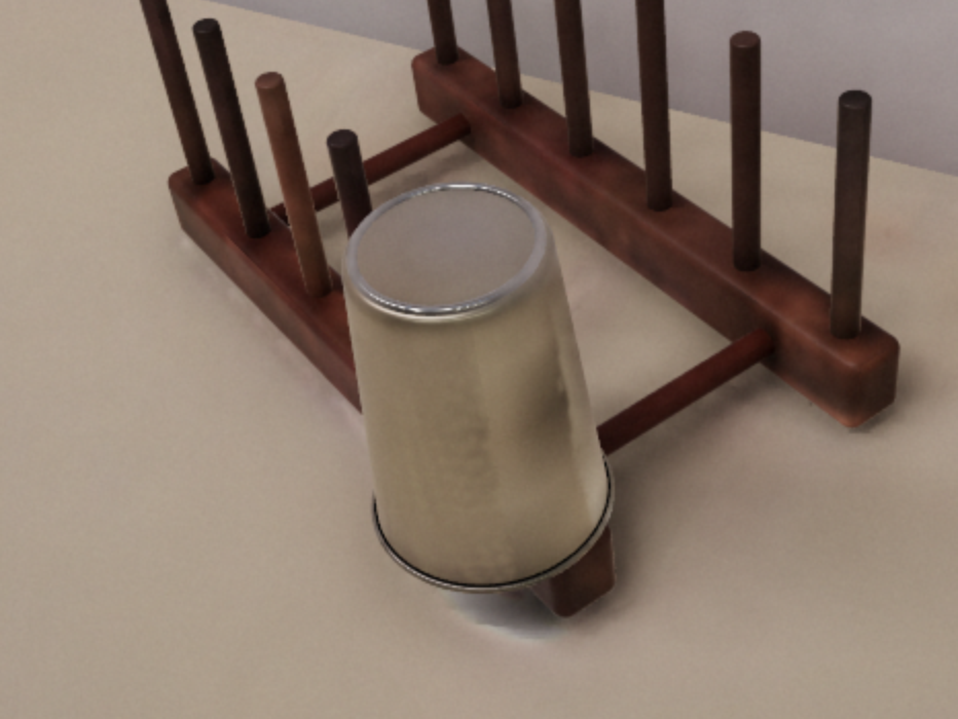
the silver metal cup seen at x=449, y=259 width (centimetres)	5.1
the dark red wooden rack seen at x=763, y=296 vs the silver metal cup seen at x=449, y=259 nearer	silver metal cup
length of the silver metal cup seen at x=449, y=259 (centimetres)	9.8
